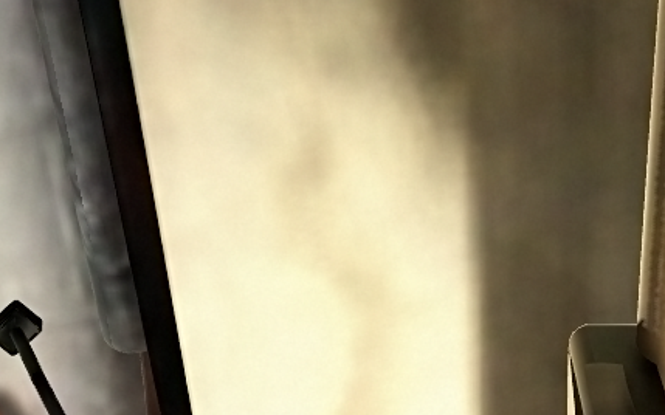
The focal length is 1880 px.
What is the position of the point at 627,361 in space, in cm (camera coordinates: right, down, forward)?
(2.5, 1.3, 15.7)

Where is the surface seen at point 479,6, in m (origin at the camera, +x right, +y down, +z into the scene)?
(0.015, -0.021, 0.194)

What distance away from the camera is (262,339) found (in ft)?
0.682

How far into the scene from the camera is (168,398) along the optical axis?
0.397 meters

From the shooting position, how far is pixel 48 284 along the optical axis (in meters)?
1.236

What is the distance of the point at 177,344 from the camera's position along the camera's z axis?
0.391 meters

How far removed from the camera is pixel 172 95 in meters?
0.194

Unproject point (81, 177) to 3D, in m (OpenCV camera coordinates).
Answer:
(-0.102, -0.012, 0.772)

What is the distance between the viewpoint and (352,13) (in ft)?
0.631

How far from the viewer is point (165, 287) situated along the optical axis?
385 millimetres

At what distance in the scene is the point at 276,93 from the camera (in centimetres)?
19.5

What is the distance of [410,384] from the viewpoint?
21.3 centimetres
